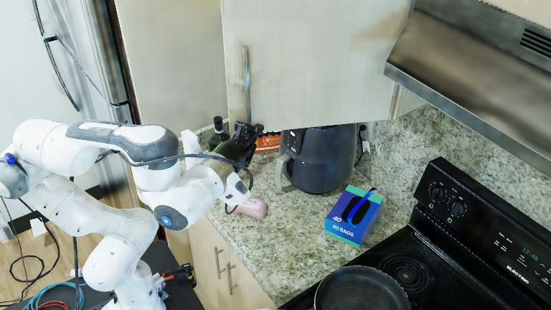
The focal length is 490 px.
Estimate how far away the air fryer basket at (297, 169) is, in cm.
178.0
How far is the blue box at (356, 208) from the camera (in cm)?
180.2
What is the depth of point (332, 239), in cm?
170.3
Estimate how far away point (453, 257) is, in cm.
155.6
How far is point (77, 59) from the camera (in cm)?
192.2
